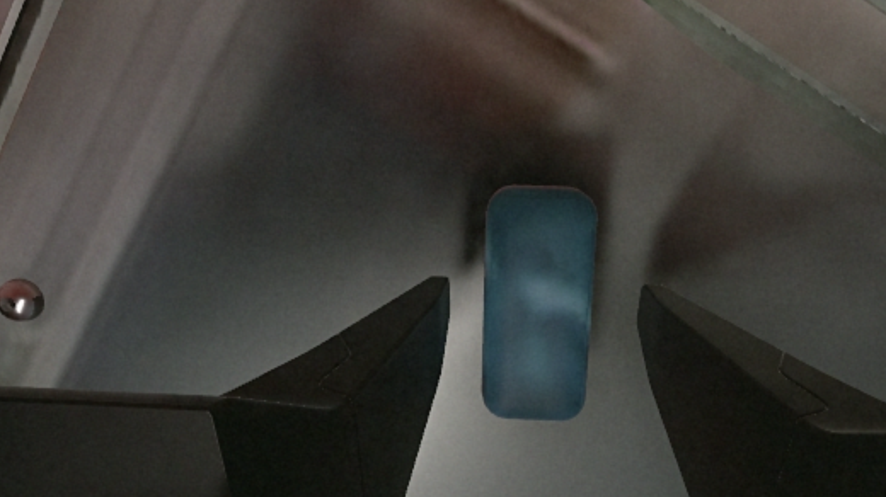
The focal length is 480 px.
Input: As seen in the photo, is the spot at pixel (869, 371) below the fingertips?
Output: Yes.
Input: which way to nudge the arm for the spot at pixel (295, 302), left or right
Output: Left.
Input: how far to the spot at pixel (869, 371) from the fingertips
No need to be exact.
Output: 3 inches.
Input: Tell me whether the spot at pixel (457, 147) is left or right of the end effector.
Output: Left.
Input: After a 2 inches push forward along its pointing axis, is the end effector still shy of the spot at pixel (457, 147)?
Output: No.
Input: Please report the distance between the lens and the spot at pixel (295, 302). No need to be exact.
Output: 5 inches.
